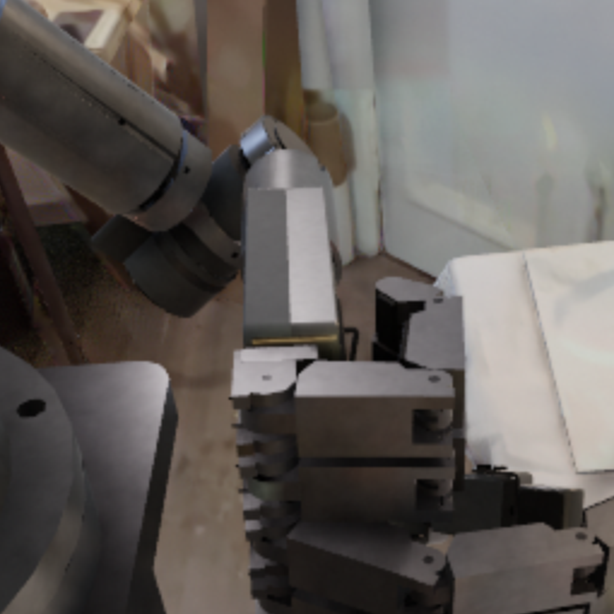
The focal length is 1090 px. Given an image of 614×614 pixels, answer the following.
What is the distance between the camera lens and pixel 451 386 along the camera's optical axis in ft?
1.18

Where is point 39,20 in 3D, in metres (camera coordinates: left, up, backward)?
(0.130, 0.140, -0.563)

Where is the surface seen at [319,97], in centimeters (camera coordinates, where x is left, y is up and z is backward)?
(-2.7, 41.8, -222.9)

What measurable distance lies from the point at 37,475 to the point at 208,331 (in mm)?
2107

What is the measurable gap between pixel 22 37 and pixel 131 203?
0.10 meters

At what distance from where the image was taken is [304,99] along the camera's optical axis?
224.0 cm

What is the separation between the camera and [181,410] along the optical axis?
2130 mm

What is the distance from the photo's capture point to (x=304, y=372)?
1.213 feet

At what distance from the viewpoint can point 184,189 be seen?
2.026ft

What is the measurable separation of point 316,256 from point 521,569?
0.14 meters

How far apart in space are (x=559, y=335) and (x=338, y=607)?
0.39 m

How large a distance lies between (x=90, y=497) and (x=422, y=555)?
0.523 feet

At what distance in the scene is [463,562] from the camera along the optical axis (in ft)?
1.21

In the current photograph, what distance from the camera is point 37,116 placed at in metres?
0.56

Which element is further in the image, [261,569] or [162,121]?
[162,121]

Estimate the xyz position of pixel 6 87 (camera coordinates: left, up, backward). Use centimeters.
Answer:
(14.3, 10.4, -55.0)

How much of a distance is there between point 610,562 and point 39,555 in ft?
0.76

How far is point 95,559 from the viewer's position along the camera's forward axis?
241 mm

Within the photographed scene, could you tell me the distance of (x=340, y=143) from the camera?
2.30 meters
